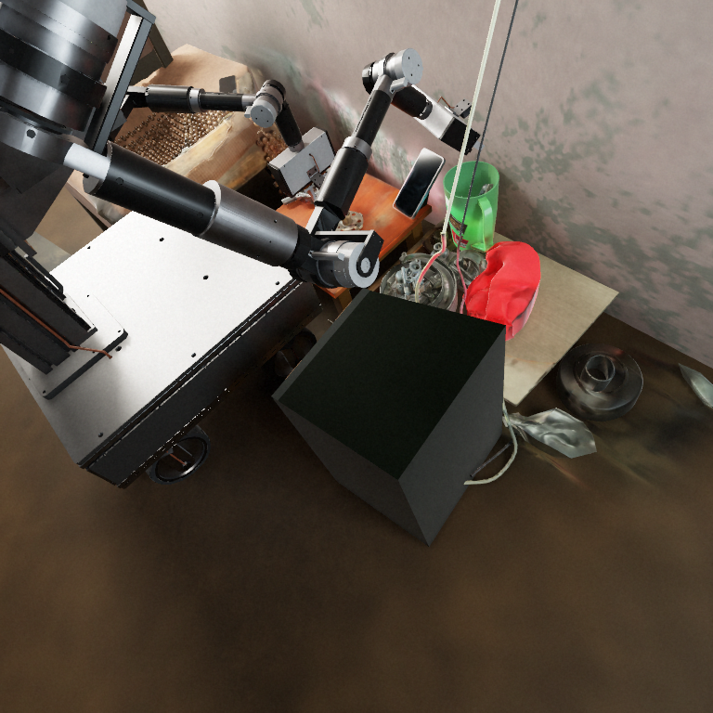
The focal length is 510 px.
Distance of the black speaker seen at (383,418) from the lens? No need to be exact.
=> 75 cm.
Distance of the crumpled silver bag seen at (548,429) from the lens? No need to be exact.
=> 104 cm.
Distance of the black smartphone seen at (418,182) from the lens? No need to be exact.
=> 127 cm.
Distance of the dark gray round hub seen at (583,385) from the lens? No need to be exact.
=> 109 cm.
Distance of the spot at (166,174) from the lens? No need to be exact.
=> 53 cm.
